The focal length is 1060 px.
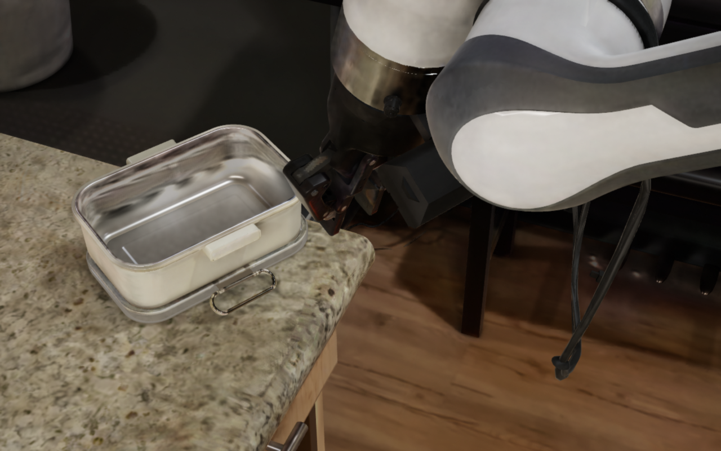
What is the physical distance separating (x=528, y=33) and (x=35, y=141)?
2155 mm

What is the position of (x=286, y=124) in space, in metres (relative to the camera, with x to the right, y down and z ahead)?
(-0.177, -0.241, 2.537)

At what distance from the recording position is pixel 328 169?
77.0 cm

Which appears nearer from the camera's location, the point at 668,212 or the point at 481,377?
the point at 668,212

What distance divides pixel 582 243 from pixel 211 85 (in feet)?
3.352

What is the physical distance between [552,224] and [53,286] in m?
1.426

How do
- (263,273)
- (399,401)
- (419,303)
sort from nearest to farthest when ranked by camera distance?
(263,273)
(399,401)
(419,303)

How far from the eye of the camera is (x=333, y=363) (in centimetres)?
107.3

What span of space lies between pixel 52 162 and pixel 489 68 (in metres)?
0.679

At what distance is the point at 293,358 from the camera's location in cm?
88.2

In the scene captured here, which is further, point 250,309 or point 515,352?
point 515,352

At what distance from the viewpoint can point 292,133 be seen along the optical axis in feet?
8.236

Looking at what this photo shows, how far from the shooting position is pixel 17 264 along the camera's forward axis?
0.963 meters

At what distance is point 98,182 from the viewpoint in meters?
0.932

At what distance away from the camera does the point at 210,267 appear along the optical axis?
0.909 meters

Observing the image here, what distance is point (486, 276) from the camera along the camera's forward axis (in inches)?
76.17

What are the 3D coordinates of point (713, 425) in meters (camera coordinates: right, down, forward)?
(0.625, 0.355, 1.875)

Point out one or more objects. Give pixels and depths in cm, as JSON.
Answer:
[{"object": "lunch box lid", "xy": [139, 316], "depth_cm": 89.9}, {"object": "dark brown wooden furniture", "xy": [488, 233], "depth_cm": 184.5}, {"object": "white lunch box", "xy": [178, 223], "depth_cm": 97.5}]
